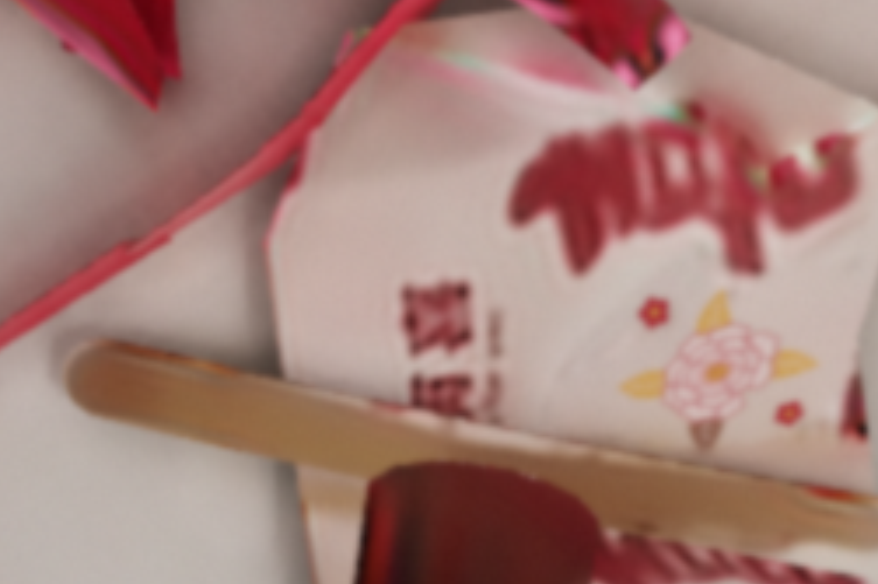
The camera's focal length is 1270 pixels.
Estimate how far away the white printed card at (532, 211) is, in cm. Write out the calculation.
Real span ≈ 9.6 cm
Opposite edges: (294, 166), (877, 276)
Span in pixels = √((877 - 294)² + (276 - 166)²) = 593 px
Depth = focal length · real span / span in pixels = 1270 · 9.6 / 593 = 20.6 cm
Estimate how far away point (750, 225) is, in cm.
20.5
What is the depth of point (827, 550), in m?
0.22
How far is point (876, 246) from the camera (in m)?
0.20
